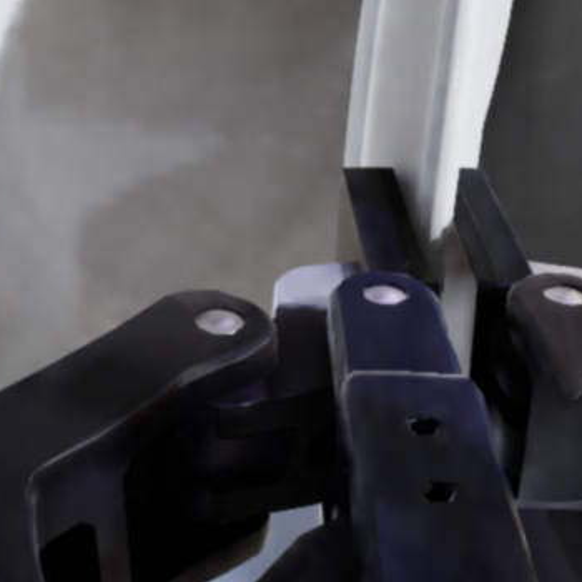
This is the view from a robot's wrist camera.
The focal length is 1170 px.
Q1. Find the distance between the spot at (446, 537) and the camera.
A: 158 mm
B: 87 mm
C: 26 mm
D: 47 mm
A1. B

Q2. what depth is the spot at (547, 167) at
A: 420 mm
B: 1806 mm
C: 871 mm
A2. A

Q3. Looking at this photo, would you say the spot at (27, 228) is nearer to the camera than the spot at (366, 291)?
A: No
B: Yes
A3. A

Q4. I need to know: is the spot at (323, 24) nearer the camera than the spot at (471, 572) is?
A: No
B: Yes
A4. A

Q5. Can you measure the spot at (446, 537) to the spot at (323, 24)?
A: 125 mm
B: 245 mm
A5. B

Q6. How far is the spot at (97, 313) from where the picture was taken?
A: 444 mm
B: 263 mm
C: 750 mm
D: 156 mm
A6. B

